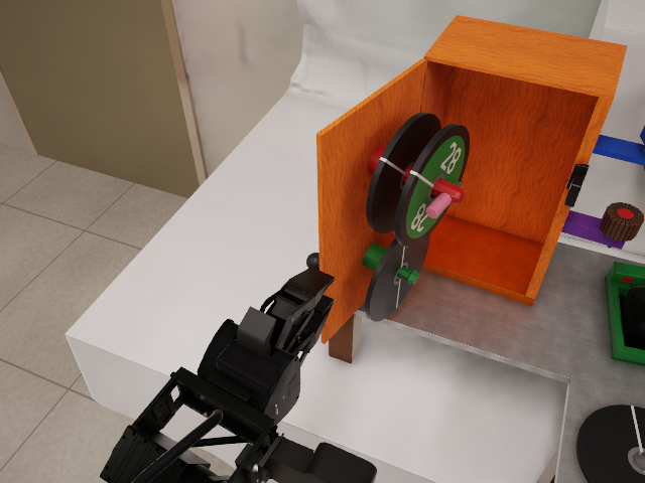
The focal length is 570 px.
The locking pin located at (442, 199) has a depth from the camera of 58 cm.
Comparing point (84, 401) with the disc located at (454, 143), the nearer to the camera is the disc located at (454, 143).
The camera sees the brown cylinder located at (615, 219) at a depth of 65 cm.
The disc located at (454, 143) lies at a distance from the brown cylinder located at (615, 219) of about 22 cm.
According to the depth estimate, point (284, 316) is 51 cm from the camera.
